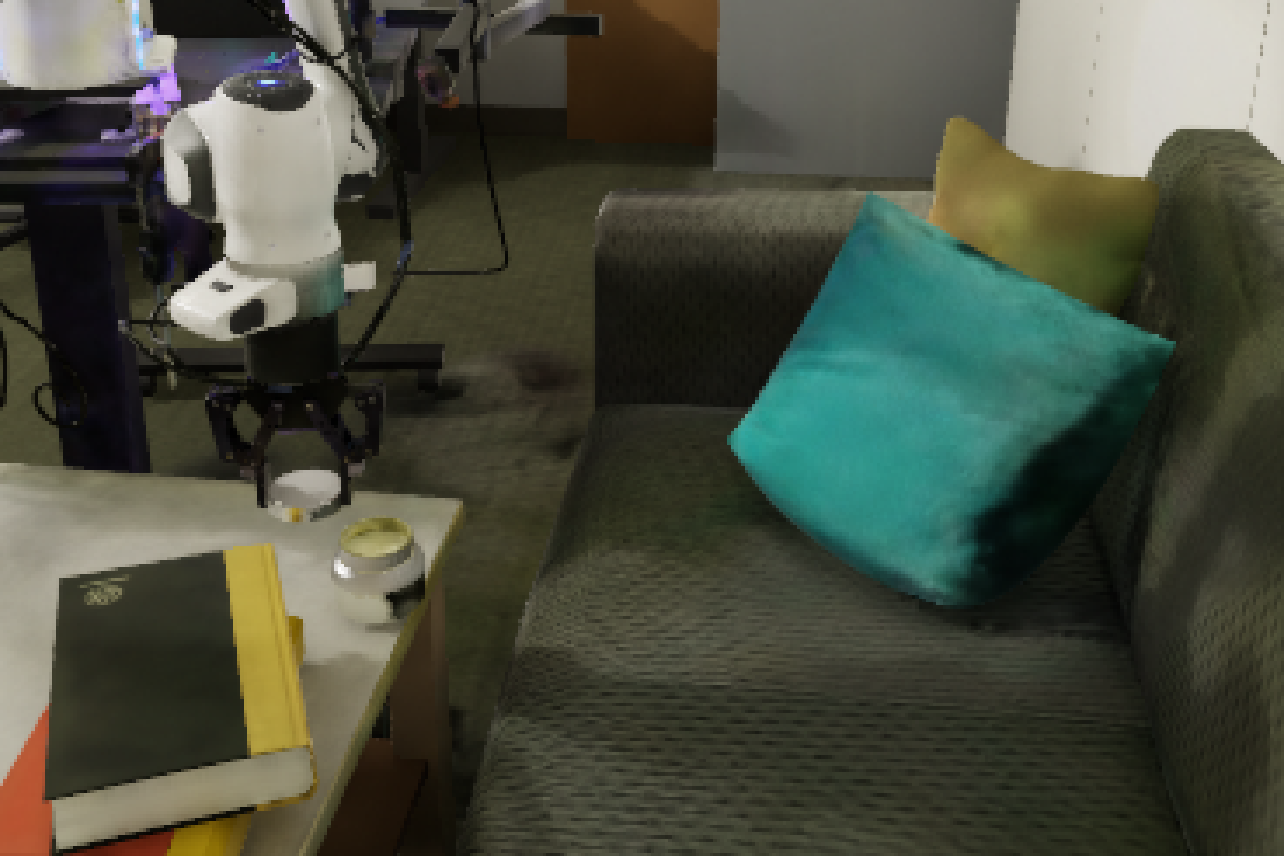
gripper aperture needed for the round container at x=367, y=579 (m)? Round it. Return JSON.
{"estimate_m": 0.08}

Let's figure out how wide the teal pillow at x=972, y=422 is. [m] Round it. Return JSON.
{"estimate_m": 0.29}

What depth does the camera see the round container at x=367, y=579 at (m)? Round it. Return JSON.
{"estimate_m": 1.08}

